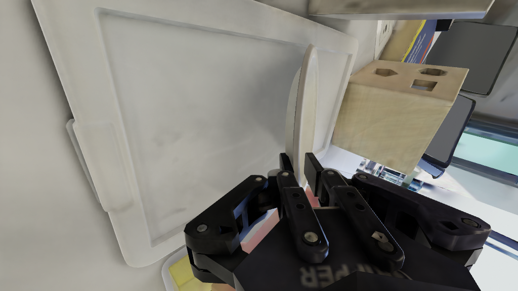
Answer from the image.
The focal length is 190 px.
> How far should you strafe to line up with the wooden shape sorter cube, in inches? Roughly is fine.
7 in to the right
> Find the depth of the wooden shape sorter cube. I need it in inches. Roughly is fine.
12 in
